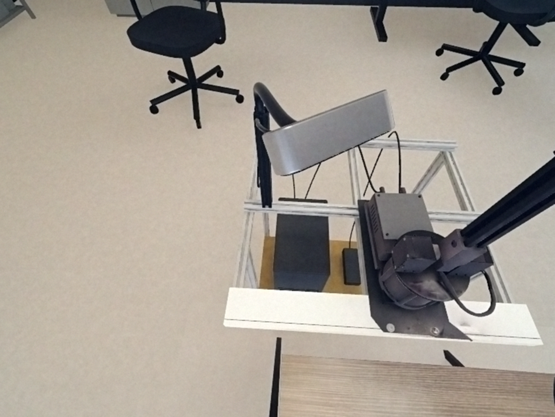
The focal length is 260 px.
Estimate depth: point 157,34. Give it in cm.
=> About 144.4 cm.
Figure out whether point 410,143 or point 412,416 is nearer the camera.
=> Point 412,416.
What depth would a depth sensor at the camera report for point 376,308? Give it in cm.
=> About 43.3 cm.
